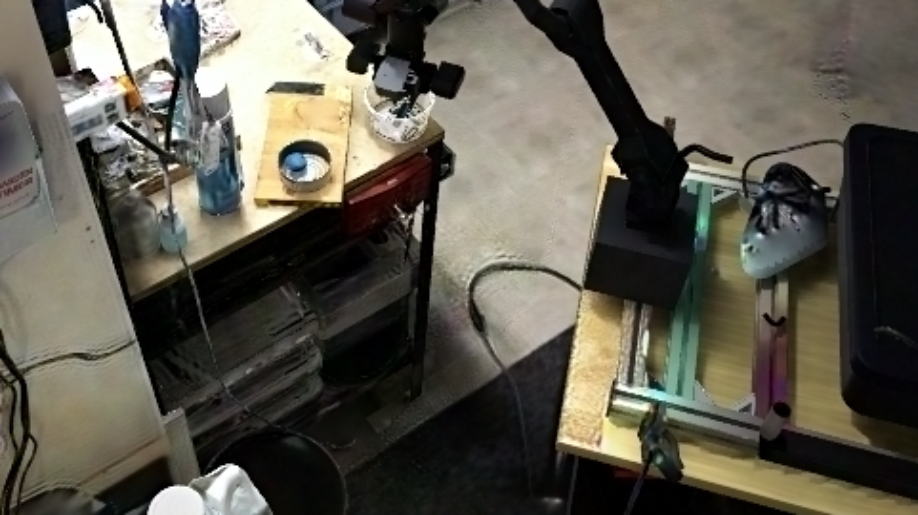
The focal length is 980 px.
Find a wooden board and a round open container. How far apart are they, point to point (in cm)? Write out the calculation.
Wooden board: pixel (317, 119), depth ≈ 164.7 cm
Round open container: pixel (306, 147), depth ≈ 158.4 cm
Difference in the image plane ≈ 5.0 cm
Depth difference = 164.7 - 158.4 = 6.3 cm
Straight-line distance = √(difference in the image plane² + depth difference²) = √(5.0² + 6.3²) = 8.0 cm
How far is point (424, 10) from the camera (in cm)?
147.0
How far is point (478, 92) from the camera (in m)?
3.017
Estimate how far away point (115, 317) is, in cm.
104.5
